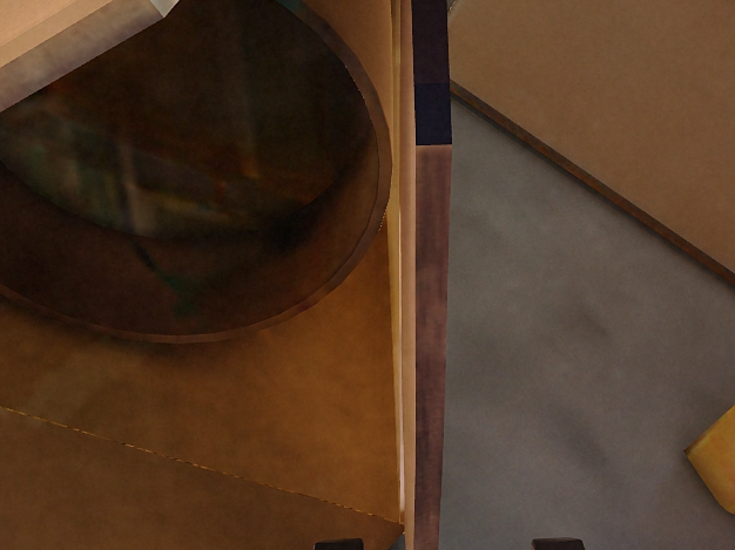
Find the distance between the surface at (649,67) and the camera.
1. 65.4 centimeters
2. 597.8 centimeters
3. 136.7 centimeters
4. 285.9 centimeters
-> 1
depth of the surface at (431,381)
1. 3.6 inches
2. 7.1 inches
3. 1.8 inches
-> 2
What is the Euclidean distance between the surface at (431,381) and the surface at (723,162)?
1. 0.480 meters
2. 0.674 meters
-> 1
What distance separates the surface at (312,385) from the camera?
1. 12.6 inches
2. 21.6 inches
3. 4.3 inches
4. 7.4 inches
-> 1
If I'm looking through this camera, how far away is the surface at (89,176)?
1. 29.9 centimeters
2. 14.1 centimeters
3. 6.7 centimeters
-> 1
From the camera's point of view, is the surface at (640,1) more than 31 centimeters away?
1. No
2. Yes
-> 2
